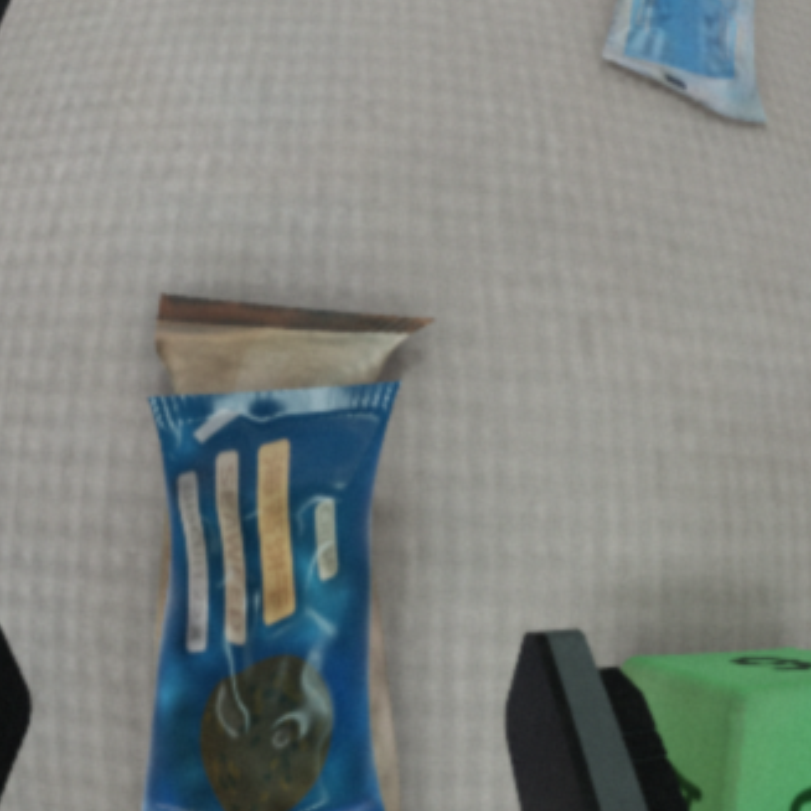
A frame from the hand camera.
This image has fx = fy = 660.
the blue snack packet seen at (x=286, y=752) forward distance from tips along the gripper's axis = 17mm
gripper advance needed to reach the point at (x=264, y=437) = 73mm
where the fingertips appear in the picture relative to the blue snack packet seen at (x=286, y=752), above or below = above
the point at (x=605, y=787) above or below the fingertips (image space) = below
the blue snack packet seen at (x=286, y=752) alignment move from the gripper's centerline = right by 1mm, down by 46mm
